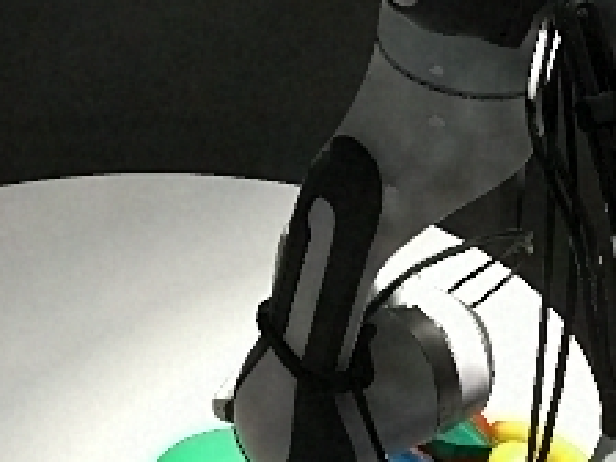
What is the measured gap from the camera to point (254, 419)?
42.16 inches

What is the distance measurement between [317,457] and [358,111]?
0.728 ft

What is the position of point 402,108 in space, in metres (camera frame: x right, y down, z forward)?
(0.054, -0.069, 0.958)

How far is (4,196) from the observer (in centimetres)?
208.8

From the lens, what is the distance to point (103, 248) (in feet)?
6.443

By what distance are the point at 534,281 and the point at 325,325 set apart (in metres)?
1.615

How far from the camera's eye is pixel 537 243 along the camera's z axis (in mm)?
2558

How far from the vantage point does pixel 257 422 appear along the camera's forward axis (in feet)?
3.507

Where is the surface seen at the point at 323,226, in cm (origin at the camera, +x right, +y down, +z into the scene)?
(0.9, -0.2, 99.2)

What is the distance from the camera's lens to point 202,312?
6.015 feet

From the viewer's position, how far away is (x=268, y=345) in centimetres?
106.0

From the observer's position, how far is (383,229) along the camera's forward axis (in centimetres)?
97.8

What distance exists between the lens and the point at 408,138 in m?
0.960

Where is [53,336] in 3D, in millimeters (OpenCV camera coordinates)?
(-270, 112, 1794)
